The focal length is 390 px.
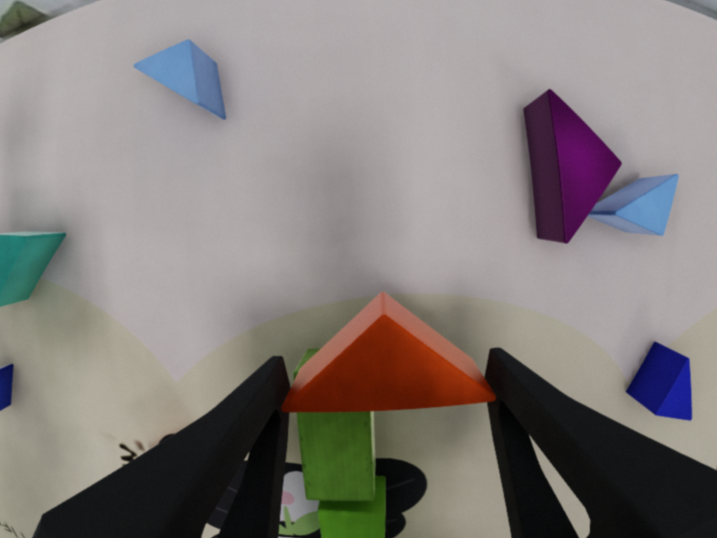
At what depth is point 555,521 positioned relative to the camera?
73mm

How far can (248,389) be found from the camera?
3.27 inches

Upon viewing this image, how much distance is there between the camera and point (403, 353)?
9.0 centimetres

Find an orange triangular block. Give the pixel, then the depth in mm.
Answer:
(384, 338), 90 mm

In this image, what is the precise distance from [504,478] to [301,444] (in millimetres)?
81

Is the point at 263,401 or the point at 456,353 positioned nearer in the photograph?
the point at 263,401

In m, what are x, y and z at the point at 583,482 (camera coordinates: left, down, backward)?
(-0.035, 0.035, -0.050)

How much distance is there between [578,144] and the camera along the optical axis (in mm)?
118

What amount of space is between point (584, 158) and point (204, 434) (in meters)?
0.14

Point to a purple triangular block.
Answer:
(563, 143)

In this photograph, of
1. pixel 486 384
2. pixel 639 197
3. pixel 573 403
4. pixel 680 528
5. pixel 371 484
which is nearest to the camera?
pixel 680 528

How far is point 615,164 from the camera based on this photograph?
0.12 meters

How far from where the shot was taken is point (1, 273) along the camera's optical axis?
5.57 inches

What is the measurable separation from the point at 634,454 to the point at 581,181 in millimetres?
101

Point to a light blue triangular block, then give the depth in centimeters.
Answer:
(186,69), 12.4 centimeters

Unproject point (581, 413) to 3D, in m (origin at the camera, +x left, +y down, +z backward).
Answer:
(-0.041, 0.027, -0.062)

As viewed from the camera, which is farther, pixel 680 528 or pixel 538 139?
pixel 538 139

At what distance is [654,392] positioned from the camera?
137 mm

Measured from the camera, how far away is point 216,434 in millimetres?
64

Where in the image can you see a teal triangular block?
(16, 268)
